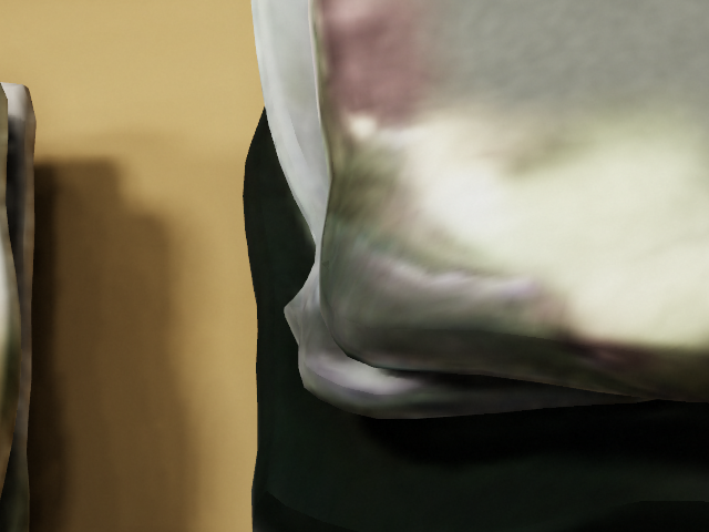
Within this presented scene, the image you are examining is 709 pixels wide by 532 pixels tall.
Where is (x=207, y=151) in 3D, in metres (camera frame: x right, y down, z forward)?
(-0.031, -0.024, 0.673)

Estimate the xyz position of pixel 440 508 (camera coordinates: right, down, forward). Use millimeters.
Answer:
(14, 40, 540)

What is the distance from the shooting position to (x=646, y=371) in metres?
0.52

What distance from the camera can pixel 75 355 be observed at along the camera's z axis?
0.65 meters

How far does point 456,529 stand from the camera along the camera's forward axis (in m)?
0.54

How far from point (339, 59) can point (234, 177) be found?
9.6cm

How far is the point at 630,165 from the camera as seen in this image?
0.55 m

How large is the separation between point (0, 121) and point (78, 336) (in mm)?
47

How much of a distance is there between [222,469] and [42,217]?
0.240ft

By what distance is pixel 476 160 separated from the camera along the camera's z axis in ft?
1.81

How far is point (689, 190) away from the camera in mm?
542

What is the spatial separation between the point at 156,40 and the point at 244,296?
0.232 ft

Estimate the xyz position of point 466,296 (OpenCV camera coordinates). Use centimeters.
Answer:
(1.8, 0.5, 53.1)

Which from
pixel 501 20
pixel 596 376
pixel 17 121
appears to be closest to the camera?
pixel 596 376

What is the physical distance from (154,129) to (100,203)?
0.02m

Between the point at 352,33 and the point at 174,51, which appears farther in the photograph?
the point at 174,51

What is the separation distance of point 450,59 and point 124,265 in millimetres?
114

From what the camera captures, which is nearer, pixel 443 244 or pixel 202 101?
pixel 443 244

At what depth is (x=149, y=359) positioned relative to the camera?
0.64 m

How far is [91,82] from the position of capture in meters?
0.69

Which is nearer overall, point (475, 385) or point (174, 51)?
point (475, 385)

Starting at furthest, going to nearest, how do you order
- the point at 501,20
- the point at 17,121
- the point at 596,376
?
the point at 17,121, the point at 501,20, the point at 596,376

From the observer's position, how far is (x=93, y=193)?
2.192 feet
